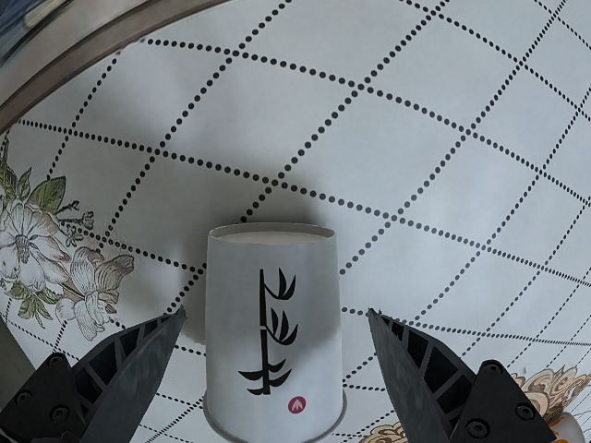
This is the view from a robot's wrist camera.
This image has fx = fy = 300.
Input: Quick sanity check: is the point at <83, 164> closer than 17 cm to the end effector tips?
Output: yes
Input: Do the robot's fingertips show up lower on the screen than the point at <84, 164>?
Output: Yes.
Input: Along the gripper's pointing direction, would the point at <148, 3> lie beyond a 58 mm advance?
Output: no
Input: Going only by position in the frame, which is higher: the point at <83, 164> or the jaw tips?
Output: The point at <83, 164>.
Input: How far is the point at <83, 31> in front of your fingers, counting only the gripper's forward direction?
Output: Approx. 3.9 cm.
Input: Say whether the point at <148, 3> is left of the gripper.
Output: yes
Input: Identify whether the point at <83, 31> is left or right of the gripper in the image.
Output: Left.
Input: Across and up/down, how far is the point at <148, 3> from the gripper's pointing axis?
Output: Left by 7.1 cm, then up by 14.7 cm.
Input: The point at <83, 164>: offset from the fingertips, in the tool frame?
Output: Left by 11.3 cm, then up by 5.9 cm, then forward by 3.5 cm.
